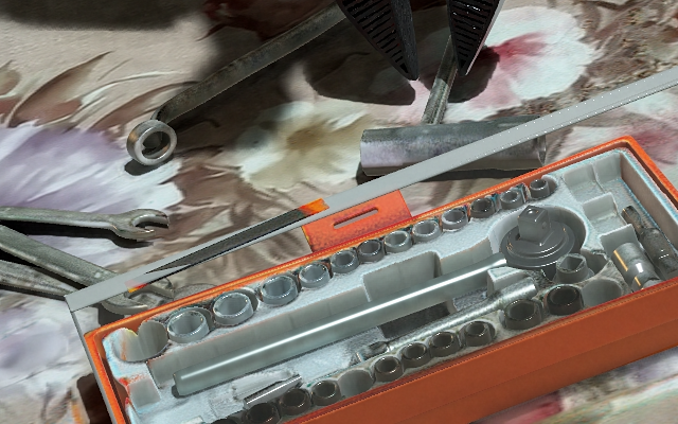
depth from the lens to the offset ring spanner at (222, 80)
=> ~1.058 metres
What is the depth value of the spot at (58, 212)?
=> ~1.003 metres
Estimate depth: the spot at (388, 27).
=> ~1.004 metres
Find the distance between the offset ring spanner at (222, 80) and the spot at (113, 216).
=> ~0.102 metres
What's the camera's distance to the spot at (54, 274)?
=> ~0.972 metres
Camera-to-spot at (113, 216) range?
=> ~0.994 metres
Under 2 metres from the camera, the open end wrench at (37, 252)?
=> yes
